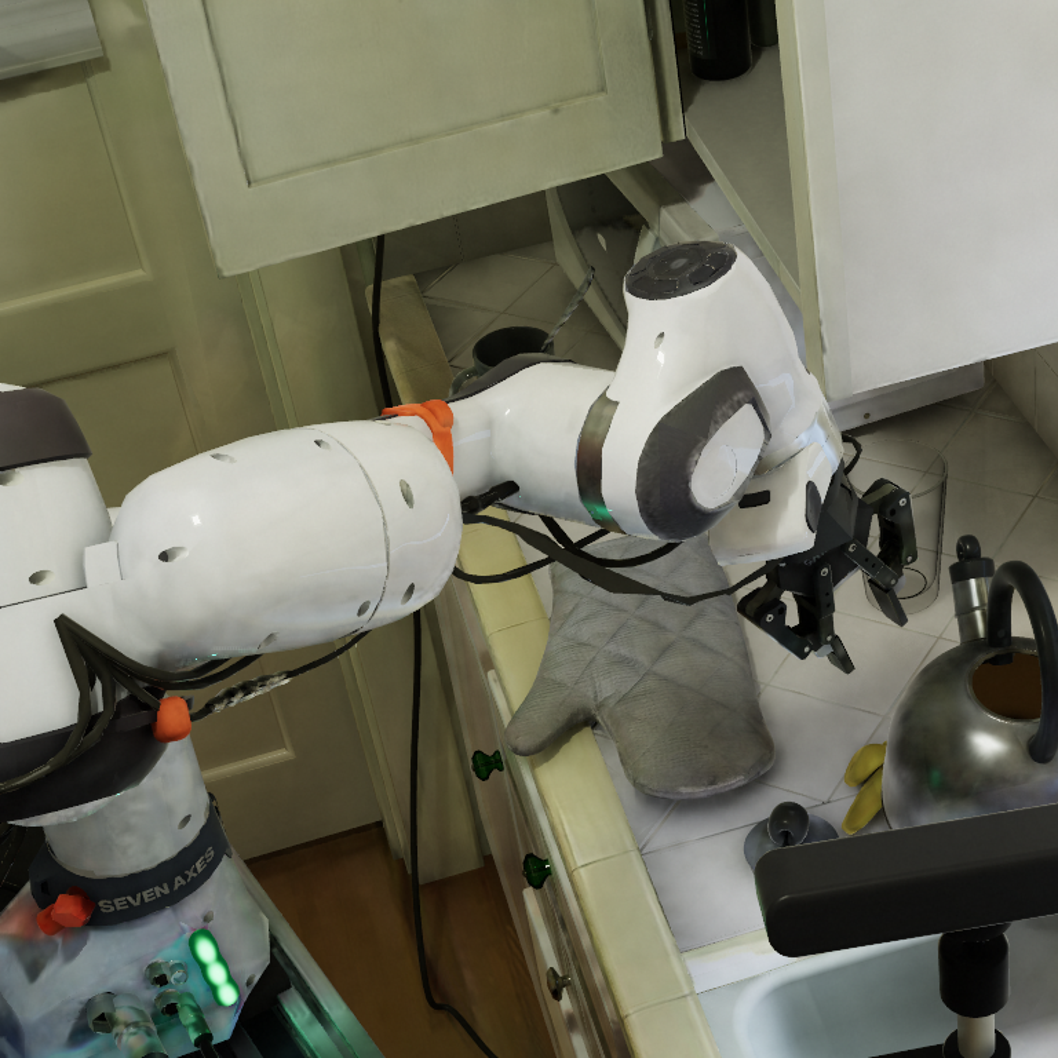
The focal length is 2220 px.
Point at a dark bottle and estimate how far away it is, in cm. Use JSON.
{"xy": [729, 36], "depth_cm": 195.1}
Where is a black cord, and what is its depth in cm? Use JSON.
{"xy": [413, 839], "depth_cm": 274.5}
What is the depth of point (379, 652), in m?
2.759
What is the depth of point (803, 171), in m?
1.490
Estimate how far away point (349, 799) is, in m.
3.031
